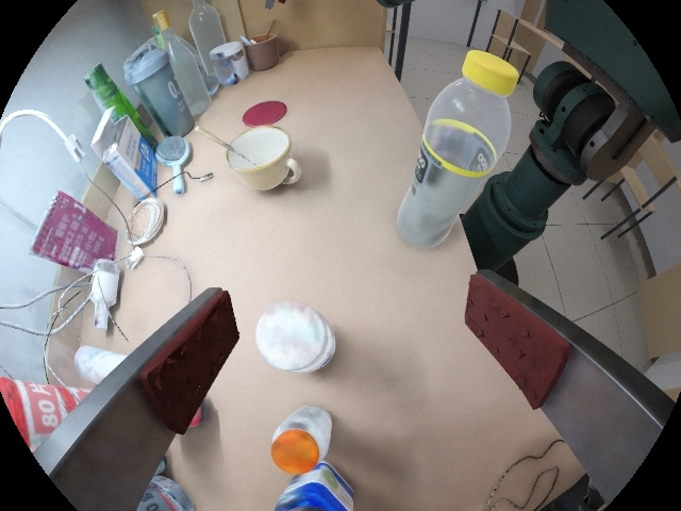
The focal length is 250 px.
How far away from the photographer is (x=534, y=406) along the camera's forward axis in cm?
3.4

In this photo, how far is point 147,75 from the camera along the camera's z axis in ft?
0.876

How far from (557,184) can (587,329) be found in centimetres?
136.8

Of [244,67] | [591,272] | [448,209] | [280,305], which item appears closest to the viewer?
[280,305]

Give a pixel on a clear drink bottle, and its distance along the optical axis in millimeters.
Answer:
[461,151], 162 millimeters

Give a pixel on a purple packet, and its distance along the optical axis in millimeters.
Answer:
(64, 238), 207 millimeters

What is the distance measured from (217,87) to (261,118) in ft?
0.834

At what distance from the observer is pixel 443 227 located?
0.264 meters

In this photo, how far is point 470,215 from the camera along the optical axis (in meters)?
0.495

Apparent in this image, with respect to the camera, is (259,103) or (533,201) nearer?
(533,201)

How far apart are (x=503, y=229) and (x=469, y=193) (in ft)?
0.880

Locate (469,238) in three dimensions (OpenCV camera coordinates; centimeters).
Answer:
(28.6, -3.6, 50.8)

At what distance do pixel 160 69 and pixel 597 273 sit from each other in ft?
7.222

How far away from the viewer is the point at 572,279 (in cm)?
103.7

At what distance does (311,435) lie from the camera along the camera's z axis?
0.489 feet

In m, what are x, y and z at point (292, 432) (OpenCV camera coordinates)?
(-0.034, 0.123, 0.144)

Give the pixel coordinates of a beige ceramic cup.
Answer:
(252, 144)

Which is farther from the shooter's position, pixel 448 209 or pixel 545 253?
pixel 545 253

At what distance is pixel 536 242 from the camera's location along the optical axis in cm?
113.6

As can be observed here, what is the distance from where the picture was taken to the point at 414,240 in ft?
0.979
